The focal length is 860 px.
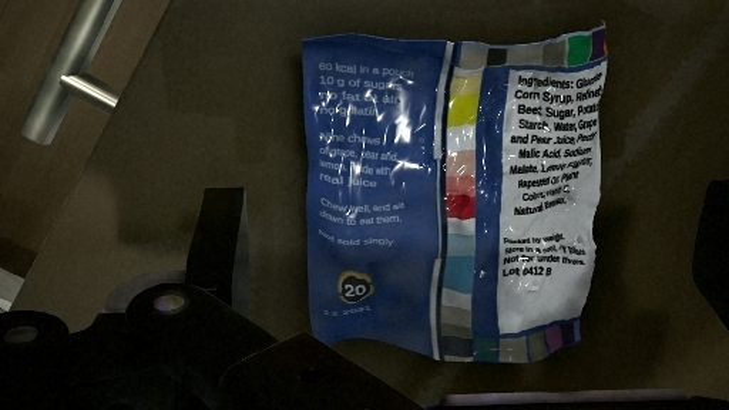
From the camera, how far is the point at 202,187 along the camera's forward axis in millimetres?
189

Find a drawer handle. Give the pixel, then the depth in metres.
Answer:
(84, 34), 0.288 metres

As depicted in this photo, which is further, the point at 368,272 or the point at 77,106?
the point at 77,106

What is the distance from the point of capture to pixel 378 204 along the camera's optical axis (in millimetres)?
181

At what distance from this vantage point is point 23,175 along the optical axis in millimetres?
1161

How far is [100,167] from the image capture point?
0.185 metres

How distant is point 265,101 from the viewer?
0.181 metres

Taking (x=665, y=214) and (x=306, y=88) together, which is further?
(x=665, y=214)

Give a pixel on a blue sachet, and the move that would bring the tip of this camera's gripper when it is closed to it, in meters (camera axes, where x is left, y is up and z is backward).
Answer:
[496, 135], offset (-0.007, 0.012, -0.001)

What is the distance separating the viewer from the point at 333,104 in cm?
17.5

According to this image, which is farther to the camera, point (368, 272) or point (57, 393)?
point (368, 272)

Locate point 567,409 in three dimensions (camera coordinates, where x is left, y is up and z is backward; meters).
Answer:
(-0.023, -0.024, -0.100)

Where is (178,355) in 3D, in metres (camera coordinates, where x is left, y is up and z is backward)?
(0.022, -0.018, -0.104)

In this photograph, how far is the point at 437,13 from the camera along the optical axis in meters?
0.175

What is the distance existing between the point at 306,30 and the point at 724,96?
0.297 feet

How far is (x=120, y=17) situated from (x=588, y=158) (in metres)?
0.986

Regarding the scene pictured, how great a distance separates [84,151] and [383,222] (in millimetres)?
1042

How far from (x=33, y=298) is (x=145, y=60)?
0.209ft

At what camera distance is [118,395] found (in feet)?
0.367
